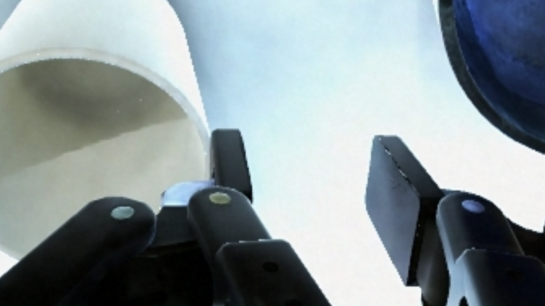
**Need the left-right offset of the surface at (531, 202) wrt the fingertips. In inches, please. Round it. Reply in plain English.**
The lateral shift required before the jaws line up with the surface at (531, 202) is 6 in to the right.

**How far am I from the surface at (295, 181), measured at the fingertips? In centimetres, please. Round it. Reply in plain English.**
The separation between the fingertips and the surface at (295, 181) measures 19 cm.

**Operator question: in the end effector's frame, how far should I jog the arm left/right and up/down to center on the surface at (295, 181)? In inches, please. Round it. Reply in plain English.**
To center the surface at (295, 181) on the tool axis, the gripper moves 1 in to the right and 3 in down.

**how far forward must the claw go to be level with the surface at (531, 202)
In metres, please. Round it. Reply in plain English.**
The fingertips would draw even with the surface at (531, 202) after a forward move of 0.17 m.

